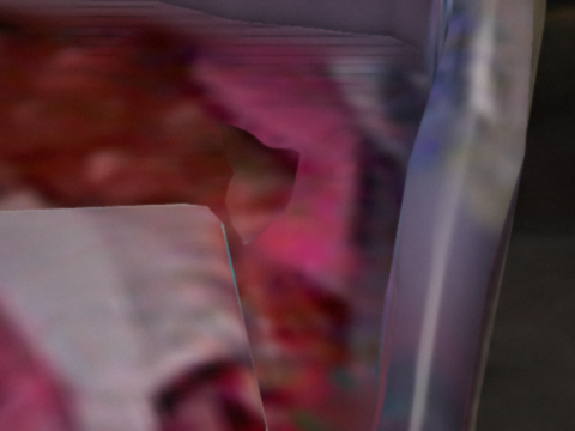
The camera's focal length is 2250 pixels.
point <4, 40> distance from lens - 20.6 inches
point <95, 292> range from camera - 17.8 inches
point <4, 40> ↔ point <34, 414> distance - 4.9 inches
